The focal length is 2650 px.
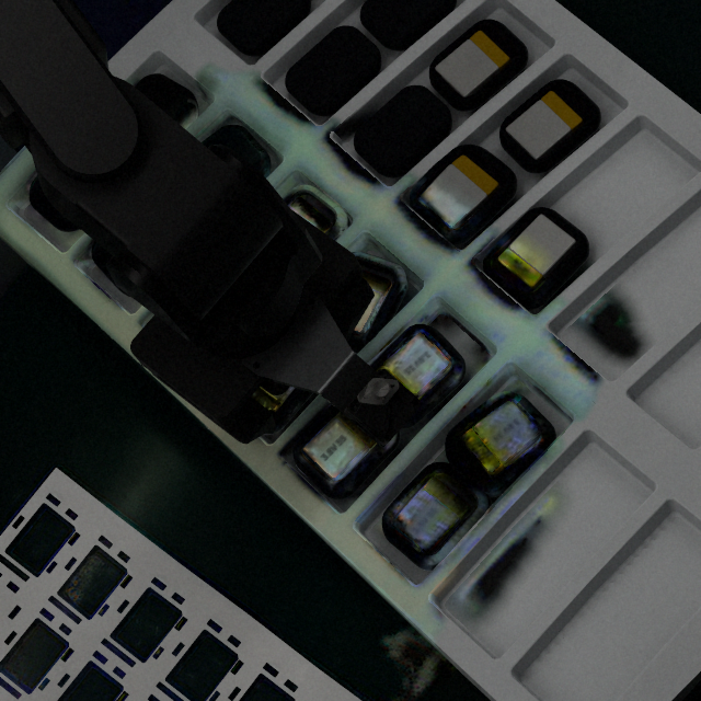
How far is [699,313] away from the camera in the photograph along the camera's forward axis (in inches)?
51.42

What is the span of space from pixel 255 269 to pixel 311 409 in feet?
0.50

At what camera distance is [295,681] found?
1302 mm

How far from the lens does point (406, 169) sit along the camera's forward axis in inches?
54.76

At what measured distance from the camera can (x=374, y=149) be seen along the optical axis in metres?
1.39

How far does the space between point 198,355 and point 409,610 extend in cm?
16.2

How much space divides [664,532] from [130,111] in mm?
337

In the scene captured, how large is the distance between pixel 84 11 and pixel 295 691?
0.70m

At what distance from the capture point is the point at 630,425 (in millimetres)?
1292

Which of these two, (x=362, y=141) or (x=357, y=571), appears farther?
(x=362, y=141)

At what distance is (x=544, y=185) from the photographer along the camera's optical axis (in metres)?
1.36

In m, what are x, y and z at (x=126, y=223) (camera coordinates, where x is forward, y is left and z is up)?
(1.157, 0.098, 0.055)

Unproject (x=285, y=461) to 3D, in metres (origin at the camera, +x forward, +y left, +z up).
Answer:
(1.334, 0.033, -0.056)

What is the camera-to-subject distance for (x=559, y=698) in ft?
4.13

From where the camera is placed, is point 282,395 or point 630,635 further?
point 282,395

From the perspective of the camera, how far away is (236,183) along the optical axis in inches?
45.80

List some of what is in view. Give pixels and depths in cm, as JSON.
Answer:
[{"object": "black casing", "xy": [487, 445], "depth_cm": 130.6}, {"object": "white sheet", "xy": [58, 484], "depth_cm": 138.3}]

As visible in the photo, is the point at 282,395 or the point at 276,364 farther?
the point at 282,395
